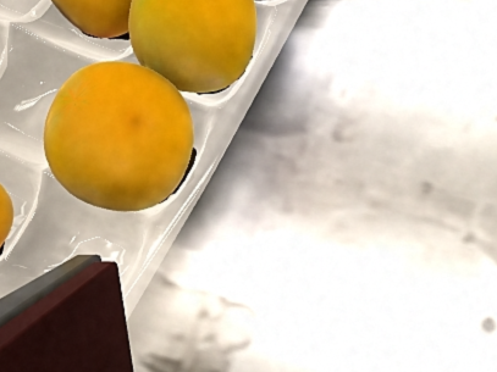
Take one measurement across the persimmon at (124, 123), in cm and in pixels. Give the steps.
Real size ≈ 5.2 cm
Endpoints: (97, 207), (144, 67)
Size in the image = √((144 - 97)² + (207 - 67)²) = 148 px
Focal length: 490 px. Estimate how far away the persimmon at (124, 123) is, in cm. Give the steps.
Depth = focal length · real size / size in the image = 490 · 5.2 / 148 = 17.2 cm
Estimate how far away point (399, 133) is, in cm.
19.8
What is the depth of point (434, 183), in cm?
19.1
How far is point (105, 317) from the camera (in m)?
0.07
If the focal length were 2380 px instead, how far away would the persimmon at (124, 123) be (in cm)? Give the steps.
Depth = focal length · real size / size in the image = 2380 · 5.2 / 148 = 83.6 cm
